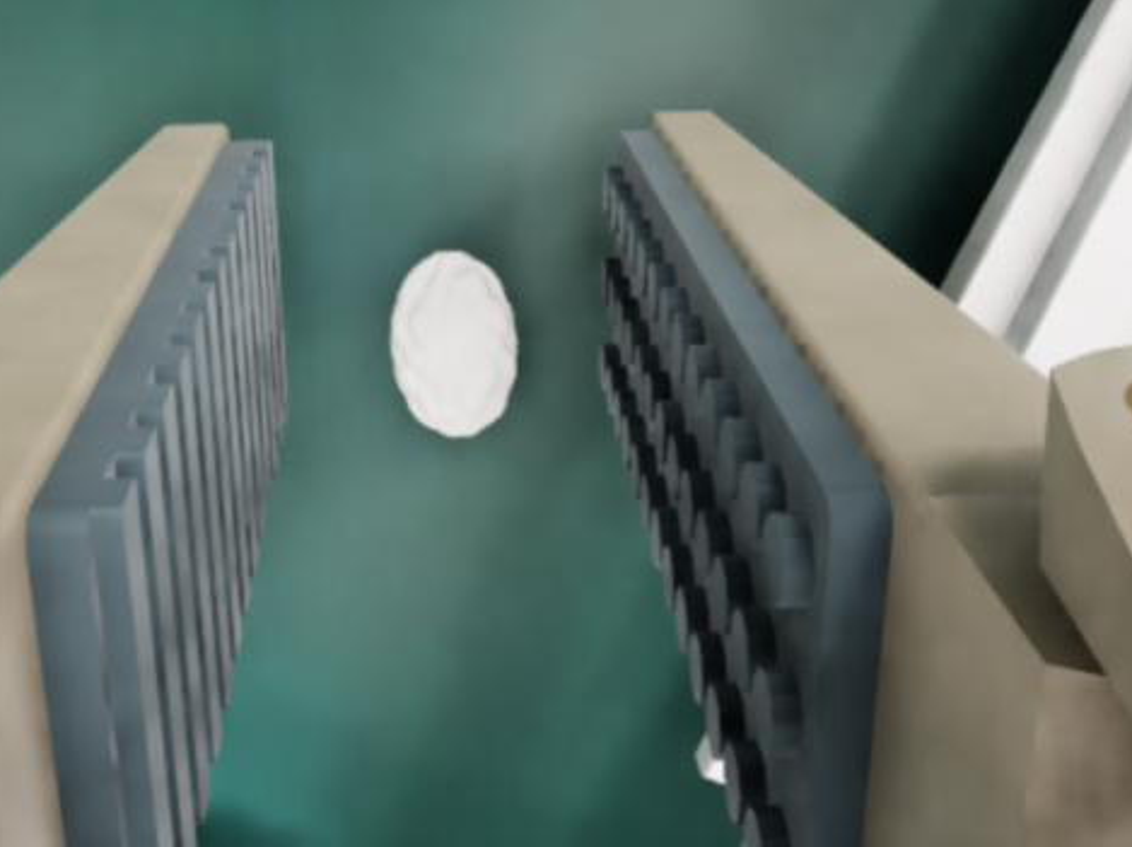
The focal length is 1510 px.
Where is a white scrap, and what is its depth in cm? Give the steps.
Pixel: (450, 370)
Edges: (454, 251), (454, 436)
Apparent size = 436 − 251 = 185 px
Real size ≈ 1.4 cm
Depth = focal length × real size / apparent size = 1510 × 1.4 / 185 = 11.4 cm
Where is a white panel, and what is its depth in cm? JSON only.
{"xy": [1087, 85], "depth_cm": 9.0}
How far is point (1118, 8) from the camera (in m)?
0.089
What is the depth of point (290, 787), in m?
0.126
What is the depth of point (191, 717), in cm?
6.1
